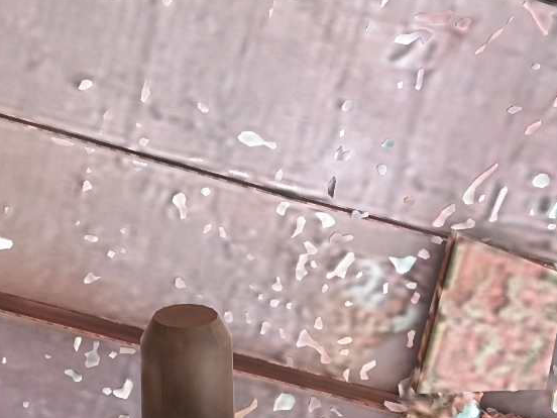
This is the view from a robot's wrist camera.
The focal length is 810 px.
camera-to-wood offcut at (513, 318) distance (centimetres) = 28.4
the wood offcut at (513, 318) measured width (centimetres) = 4.5
